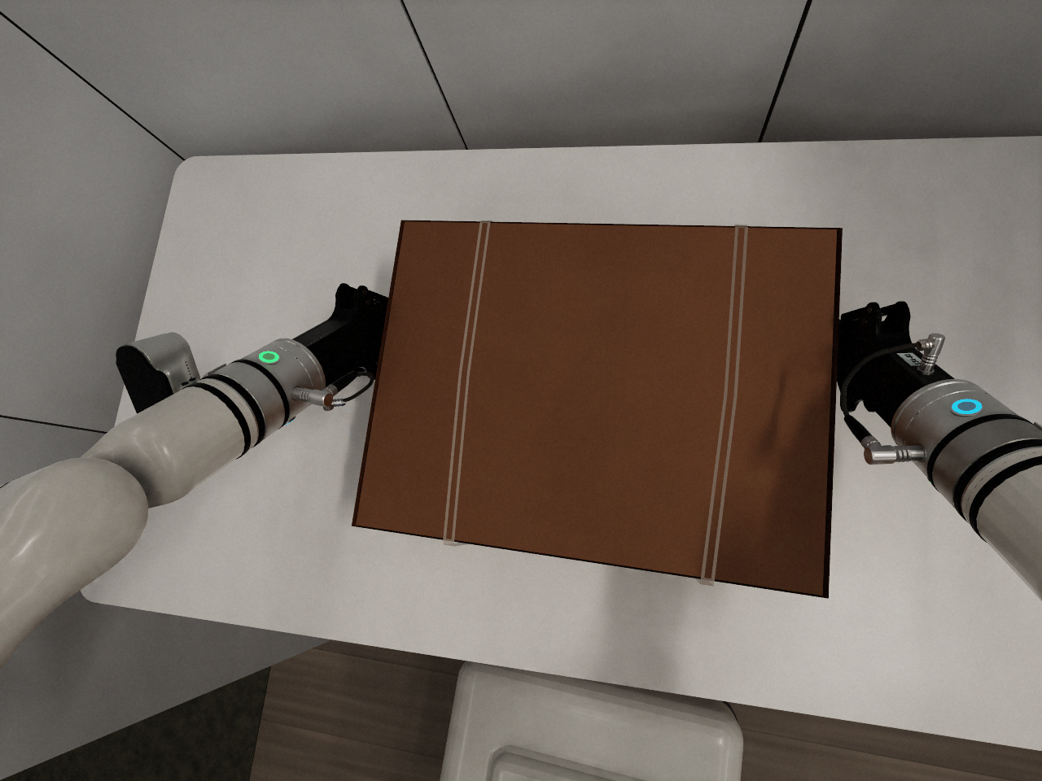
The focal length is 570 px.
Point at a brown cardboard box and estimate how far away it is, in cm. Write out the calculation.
Position in the image: (715, 428)
Endpoints: (372, 395), (835, 413)
Span in pixels = sqrt((835 - 372)^2 + (413 - 395)^2) = 463 px
Real span: about 37.6 cm
Depth = focal length * real span / span in pixels = 570 * 37.6 / 463 = 46.3 cm
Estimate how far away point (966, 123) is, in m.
0.647
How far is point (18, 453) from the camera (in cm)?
68.1
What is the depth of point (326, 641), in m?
1.329
